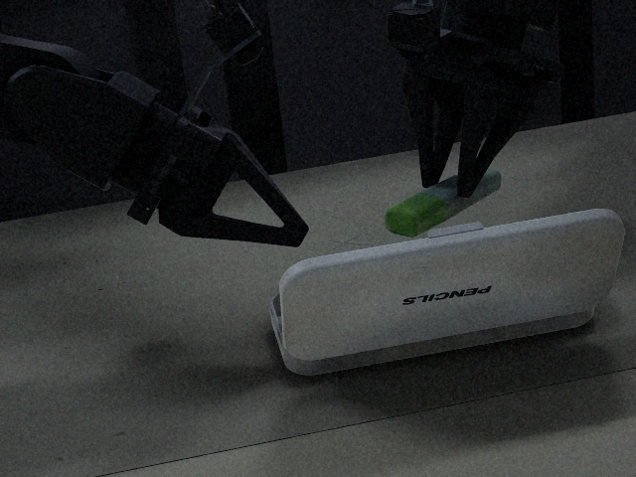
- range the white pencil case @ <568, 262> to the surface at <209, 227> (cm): 22
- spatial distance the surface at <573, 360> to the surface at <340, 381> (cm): 14
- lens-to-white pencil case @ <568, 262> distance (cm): 83
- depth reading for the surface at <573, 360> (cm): 86
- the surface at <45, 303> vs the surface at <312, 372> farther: surface at <45, 303>
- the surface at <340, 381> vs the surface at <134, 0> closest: surface at <340, 381>
